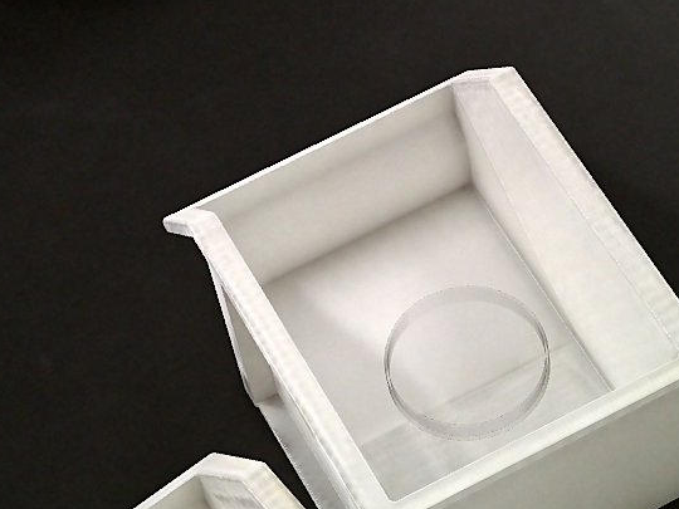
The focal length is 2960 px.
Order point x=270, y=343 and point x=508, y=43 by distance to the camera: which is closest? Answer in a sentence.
That's point x=270, y=343.

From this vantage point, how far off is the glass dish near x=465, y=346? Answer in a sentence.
It's 1.34 metres away.

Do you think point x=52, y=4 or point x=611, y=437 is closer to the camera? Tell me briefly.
Point x=611, y=437.

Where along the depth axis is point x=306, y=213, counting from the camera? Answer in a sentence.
The camera is 1.36 metres from point x=306, y=213.

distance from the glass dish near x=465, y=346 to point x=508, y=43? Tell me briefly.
About 0.18 metres, straight-line.

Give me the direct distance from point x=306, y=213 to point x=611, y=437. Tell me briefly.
Around 0.21 metres.

